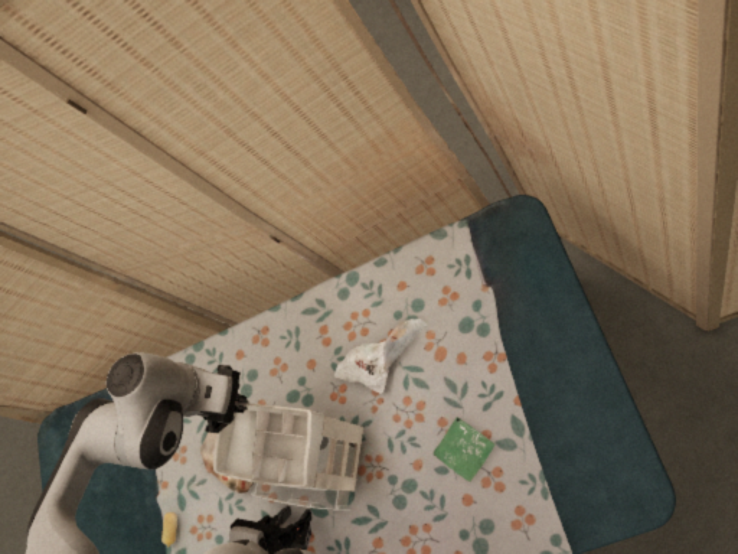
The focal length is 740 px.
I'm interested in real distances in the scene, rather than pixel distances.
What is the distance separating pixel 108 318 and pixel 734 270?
148.4cm

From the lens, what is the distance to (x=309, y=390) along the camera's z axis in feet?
5.440

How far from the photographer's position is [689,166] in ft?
3.852

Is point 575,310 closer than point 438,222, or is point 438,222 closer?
point 575,310

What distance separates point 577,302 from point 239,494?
2.773ft

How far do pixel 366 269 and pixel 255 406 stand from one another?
436 millimetres

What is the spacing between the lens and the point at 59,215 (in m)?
1.488

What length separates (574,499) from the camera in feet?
4.521

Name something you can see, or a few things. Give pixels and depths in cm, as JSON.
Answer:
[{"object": "green tea bag packet", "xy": [466, 450], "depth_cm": 147.5}]

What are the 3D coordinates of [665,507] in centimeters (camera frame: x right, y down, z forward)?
(52.7, 40.9, 131.6)

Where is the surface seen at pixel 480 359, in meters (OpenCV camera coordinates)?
(0.230, 0.171, 1.524)

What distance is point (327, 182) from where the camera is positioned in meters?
1.543

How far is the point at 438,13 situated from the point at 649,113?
16.87 inches

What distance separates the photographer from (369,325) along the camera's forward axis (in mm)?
1646

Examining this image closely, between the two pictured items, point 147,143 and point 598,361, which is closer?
point 147,143

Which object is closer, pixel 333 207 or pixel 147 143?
pixel 147 143

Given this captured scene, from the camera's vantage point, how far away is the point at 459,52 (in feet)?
4.682

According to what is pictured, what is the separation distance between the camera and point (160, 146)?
4.152 ft
